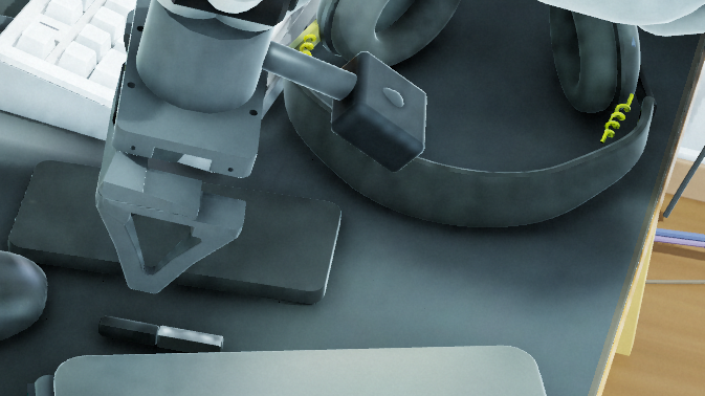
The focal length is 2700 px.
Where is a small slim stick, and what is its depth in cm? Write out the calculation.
Position in the image: (128, 331)
Endpoints: (98, 325), (223, 347)
Size in pixels = √((223 - 98)² + (347 - 325)²) = 127 px
Real size ≈ 6.2 cm
Depth = focal length · real size / size in pixels = 2700 · 6.2 / 127 = 131.8 cm
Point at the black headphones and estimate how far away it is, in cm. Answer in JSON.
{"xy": [609, 52], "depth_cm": 145.2}
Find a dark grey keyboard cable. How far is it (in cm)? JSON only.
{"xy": [0, 22], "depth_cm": 149.5}
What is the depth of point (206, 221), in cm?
121.8
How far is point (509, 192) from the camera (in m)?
1.40
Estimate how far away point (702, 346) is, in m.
2.51
